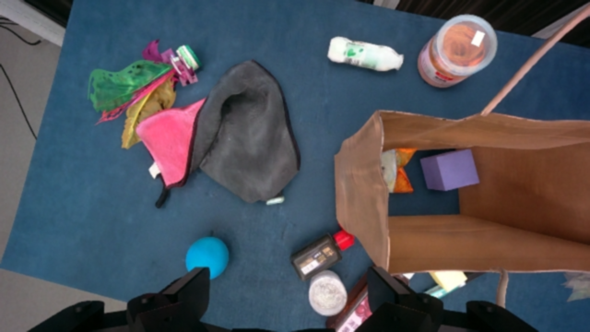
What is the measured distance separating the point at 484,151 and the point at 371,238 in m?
0.250

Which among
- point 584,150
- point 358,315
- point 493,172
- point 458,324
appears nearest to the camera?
point 458,324

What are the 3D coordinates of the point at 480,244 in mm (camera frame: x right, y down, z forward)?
(174, 74, 231)

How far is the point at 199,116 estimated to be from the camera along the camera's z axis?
0.375m

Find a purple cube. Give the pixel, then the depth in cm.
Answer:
(445,164), 35.1 cm

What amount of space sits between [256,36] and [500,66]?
1.339ft

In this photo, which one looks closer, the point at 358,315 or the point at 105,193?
the point at 358,315

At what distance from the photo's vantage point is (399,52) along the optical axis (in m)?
0.415

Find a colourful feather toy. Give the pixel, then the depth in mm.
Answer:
[145, 80], 389 mm

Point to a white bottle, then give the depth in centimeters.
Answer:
(364, 56), 38.4 centimeters

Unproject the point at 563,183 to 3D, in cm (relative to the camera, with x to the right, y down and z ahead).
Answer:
(25.0, 1.6, 23.0)

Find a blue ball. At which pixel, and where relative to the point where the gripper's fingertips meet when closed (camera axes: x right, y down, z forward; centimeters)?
(206, 252), offset (-12.6, 6.0, 22.1)

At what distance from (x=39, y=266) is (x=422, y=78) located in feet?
2.378

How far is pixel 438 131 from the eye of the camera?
0.710 ft

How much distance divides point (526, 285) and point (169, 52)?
679 mm

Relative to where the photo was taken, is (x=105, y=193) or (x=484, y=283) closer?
(x=484, y=283)

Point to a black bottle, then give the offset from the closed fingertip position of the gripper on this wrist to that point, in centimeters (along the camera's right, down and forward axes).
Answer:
(303, 261), offset (1.7, 8.0, 23.7)

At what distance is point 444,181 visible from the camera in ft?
1.150

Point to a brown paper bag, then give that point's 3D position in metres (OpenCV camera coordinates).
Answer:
(515,185), at (0.258, 0.023, 0.290)

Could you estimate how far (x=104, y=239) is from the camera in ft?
1.387

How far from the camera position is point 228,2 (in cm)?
42.8

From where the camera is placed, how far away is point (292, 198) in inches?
16.28

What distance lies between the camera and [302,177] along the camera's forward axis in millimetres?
414
